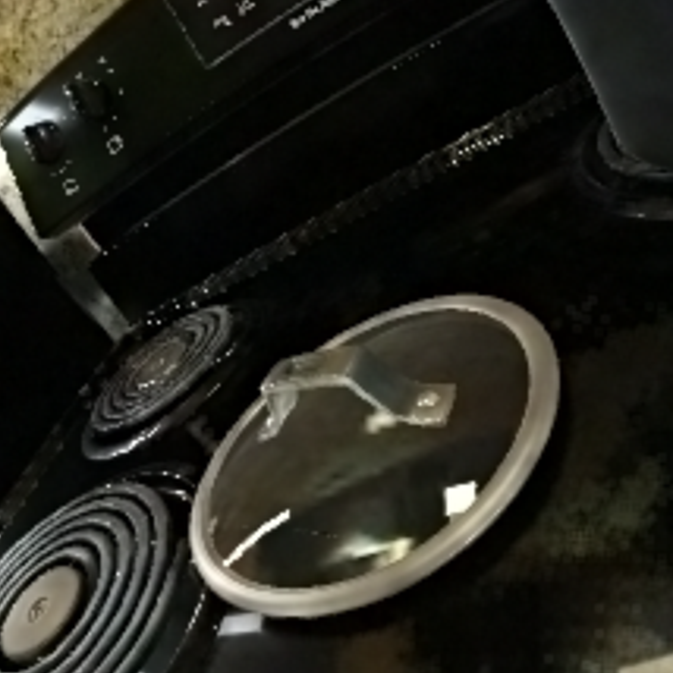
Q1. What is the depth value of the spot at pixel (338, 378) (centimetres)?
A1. 21.6 centimetres or so.

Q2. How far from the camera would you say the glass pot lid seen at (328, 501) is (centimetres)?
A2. Close to 20.8 centimetres.

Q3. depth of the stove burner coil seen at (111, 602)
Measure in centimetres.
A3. The camera is 22.7 centimetres from the stove burner coil seen at (111, 602).

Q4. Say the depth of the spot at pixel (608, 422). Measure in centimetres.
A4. About 18.4 centimetres.

